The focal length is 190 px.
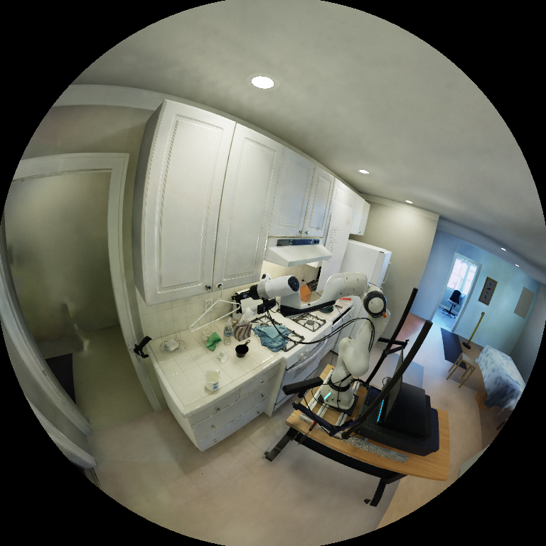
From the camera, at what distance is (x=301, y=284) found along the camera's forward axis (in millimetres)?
2431

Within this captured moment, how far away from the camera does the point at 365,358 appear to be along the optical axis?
0.762m

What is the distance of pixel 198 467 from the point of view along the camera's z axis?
0.883m

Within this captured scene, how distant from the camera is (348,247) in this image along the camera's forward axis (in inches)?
91.70

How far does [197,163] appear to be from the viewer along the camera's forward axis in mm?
686

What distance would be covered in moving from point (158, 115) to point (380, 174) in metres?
1.837

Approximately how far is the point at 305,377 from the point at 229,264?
1.469 meters

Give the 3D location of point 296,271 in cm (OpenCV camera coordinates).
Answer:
(27.9, -2.1, 222.2)

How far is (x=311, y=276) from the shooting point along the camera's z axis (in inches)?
100.89

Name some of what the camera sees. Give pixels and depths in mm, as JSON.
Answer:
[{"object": "counter drawer", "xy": [232, 429], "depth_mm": 1174}, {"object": "cabinet door", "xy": [244, 190], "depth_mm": 926}]

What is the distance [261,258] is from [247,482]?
1809 millimetres

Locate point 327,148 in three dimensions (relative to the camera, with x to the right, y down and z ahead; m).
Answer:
(0.436, -0.994, 1.264)

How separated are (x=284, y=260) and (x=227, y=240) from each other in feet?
1.293

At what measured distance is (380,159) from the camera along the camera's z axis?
112.2cm

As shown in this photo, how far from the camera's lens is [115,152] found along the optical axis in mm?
578

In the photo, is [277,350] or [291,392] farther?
[277,350]

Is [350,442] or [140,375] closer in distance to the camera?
[350,442]

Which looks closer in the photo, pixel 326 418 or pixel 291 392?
pixel 291 392
